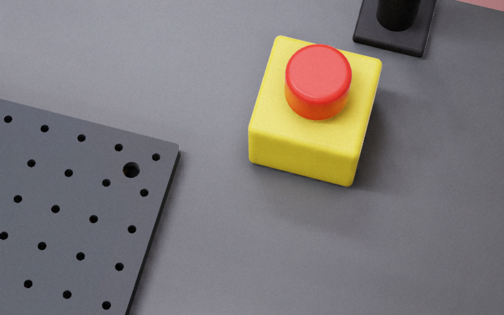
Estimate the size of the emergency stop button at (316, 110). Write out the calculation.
True size ~ 7.0 cm
Endpoints: (257, 95), (368, 124)
Apparent size = sqrt((368 - 257)**2 + (124 - 95)**2) = 115 px
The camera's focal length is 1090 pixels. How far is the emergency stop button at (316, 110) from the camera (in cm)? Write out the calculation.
Distance = focal length * true size / apparent size = 1090 * 7.0 / 115 = 66.3 cm
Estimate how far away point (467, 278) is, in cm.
68.4
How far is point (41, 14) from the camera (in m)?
0.758
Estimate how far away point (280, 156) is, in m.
0.688
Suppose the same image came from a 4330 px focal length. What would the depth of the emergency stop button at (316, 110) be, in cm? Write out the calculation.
Distance = focal length * true size / apparent size = 4330 * 7.0 / 115 = 263.6 cm
